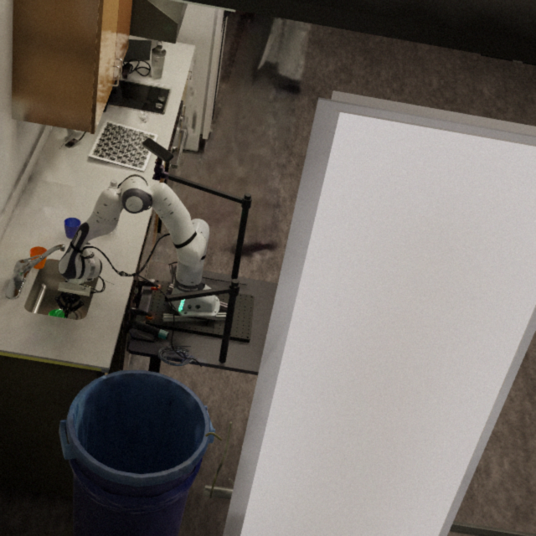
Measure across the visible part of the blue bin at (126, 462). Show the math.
Real size ≈ 53.6 cm
Edge pixels: (63, 453), (205, 453)
Apparent size = 205 - 63 = 142 px
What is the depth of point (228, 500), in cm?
481.5
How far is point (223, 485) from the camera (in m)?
4.882
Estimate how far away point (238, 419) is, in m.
5.239
